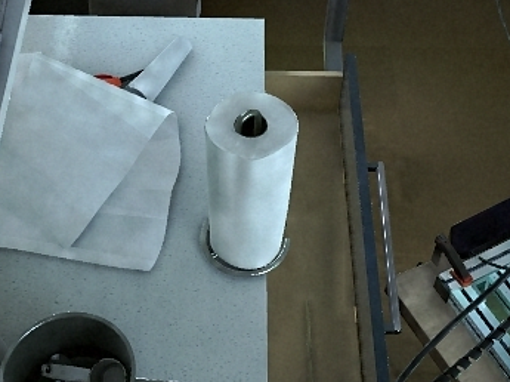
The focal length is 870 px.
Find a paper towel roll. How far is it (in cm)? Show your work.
Position in the image: (257, 169)
Endpoints: (207, 180), (290, 180)
Size in pixels = 290 - 207 = 83 px
Physical size ≈ 11.5 cm
Distance from the camera = focal length * physical size / size in pixels = 870 * 11.5 / 83 = 120.5 cm
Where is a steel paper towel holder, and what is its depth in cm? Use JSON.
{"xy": [225, 270], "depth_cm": 132.2}
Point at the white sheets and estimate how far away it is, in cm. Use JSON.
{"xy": [80, 205], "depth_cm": 136.1}
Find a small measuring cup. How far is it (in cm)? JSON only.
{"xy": [114, 373], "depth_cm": 120.3}
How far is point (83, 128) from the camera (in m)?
1.421
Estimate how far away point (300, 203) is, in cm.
161.7
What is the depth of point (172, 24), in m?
1.650
